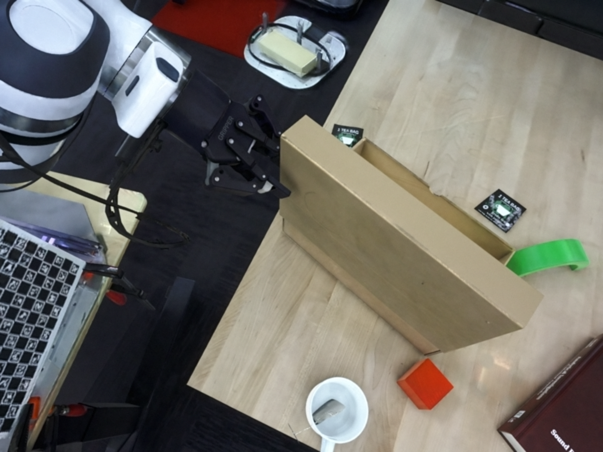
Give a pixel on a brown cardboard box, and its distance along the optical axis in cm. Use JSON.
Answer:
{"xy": [383, 214], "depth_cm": 41.5}

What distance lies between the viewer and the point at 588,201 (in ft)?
2.54

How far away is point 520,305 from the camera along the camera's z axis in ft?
1.25

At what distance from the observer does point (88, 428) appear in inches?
37.48

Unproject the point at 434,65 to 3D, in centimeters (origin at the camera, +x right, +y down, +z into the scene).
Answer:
(30.6, -37.1, 90.9)

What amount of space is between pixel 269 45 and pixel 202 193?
874 millimetres

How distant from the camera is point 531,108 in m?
0.87

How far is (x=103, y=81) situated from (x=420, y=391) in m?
0.55

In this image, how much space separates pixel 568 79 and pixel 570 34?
0.376ft

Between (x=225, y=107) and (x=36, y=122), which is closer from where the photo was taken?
(x=36, y=122)

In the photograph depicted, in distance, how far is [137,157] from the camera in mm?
411

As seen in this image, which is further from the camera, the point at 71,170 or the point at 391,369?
the point at 71,170

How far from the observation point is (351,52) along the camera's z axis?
213.2cm

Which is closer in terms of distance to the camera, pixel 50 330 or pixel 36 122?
pixel 36 122

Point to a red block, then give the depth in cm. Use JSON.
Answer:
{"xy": [432, 386], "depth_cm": 57.0}

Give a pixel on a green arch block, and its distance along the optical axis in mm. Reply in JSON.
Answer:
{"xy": [574, 254], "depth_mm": 649}

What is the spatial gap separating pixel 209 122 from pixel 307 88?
1677 mm

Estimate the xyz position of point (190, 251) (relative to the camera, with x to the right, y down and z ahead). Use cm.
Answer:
(-45.8, 10.4, 161.7)

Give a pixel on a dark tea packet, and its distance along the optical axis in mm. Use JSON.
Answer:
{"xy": [496, 206], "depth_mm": 755}

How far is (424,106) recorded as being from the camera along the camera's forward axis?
857mm

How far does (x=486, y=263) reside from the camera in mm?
398
